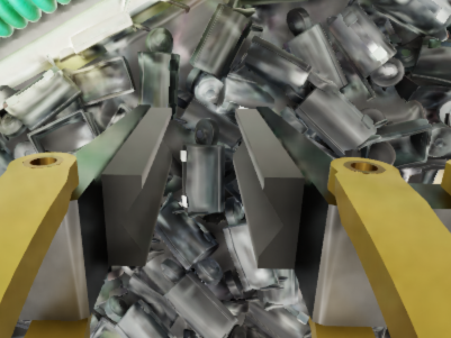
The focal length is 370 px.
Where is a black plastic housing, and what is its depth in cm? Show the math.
Pixel: (199, 300)
Opposite edges: (180, 315), (212, 293)
Apparent size = √((212 - 180)² + (315 - 293)²) = 39 px
Actual size ≈ 1.5 cm
Depth = focal length · actual size / apparent size = 370 · 1.5 / 39 = 14.2 cm
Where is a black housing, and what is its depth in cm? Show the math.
Pixel: (208, 185)
Opposite edges: (198, 121), (198, 215)
Apparent size = 215 - 121 = 94 px
Actual size ≈ 3.7 cm
Depth = focal length · actual size / apparent size = 370 · 3.7 / 94 = 14.6 cm
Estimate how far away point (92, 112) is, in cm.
16.9
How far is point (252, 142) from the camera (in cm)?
9.0
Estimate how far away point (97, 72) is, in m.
0.165
